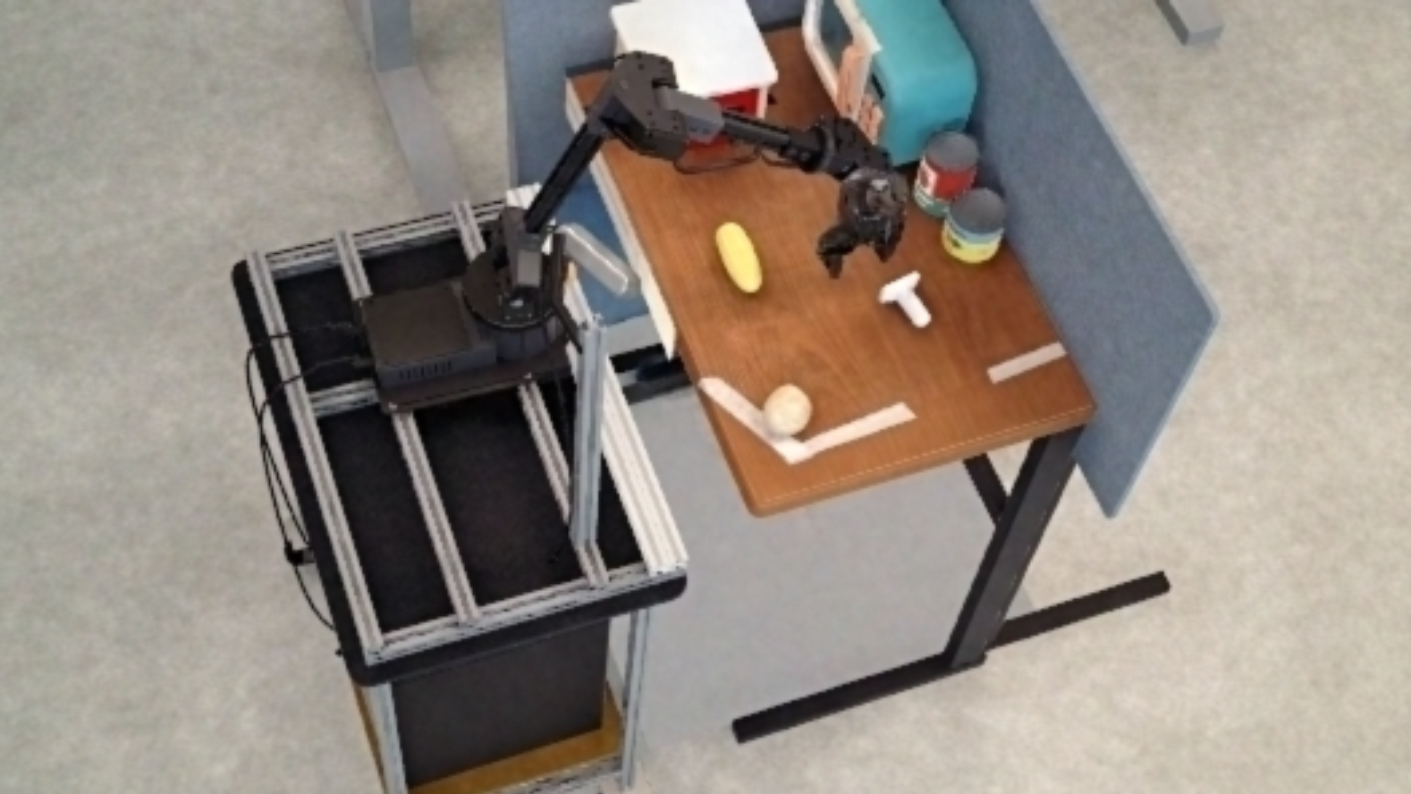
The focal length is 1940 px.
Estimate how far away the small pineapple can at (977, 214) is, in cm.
212.1
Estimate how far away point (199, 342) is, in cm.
278.3
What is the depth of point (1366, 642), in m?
2.704
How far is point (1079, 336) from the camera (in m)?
2.067
